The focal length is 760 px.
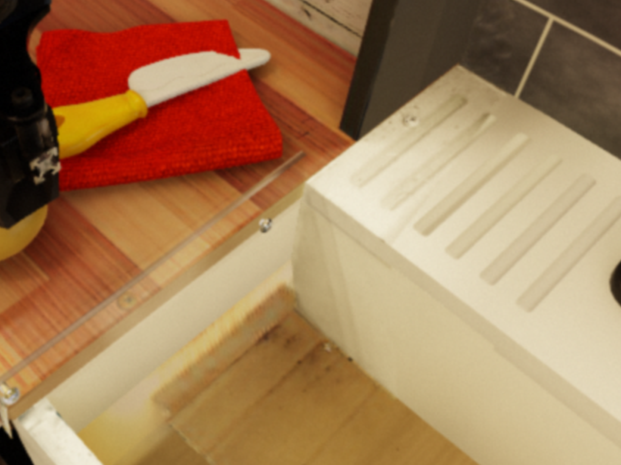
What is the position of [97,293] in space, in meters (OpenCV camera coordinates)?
(-0.086, 0.024, 0.300)

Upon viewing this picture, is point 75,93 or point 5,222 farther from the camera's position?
point 75,93

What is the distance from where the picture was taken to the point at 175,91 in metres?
0.358

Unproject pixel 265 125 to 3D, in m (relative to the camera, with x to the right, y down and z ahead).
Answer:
(-0.021, -0.049, 0.351)

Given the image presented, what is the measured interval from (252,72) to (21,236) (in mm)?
153

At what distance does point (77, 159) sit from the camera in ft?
1.072

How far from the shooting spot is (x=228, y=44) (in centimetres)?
38.6

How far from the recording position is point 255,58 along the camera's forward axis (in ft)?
1.252

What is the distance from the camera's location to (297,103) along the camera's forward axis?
37.8 cm

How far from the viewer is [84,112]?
0.332 m

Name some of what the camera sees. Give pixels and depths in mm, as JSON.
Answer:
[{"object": "toy knife", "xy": [128, 108], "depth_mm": 342}, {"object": "cloth", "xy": [225, 128], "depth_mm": 348}]

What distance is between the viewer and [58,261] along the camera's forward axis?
30.7 centimetres

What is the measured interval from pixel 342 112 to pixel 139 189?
4.24 inches

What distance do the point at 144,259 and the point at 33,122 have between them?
112 millimetres

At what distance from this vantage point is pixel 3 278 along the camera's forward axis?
29.9 centimetres

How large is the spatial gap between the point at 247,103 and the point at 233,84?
0.015 m
